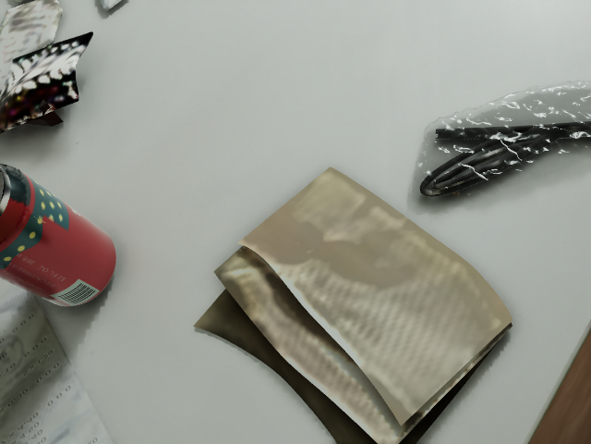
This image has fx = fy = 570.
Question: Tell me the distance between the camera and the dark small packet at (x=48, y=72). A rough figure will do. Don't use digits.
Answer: Fifty-two centimetres

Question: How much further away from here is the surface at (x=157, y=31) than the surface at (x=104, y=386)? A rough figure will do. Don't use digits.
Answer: Fourteen centimetres

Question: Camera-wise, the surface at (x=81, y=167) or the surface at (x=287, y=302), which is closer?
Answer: The surface at (x=287, y=302)

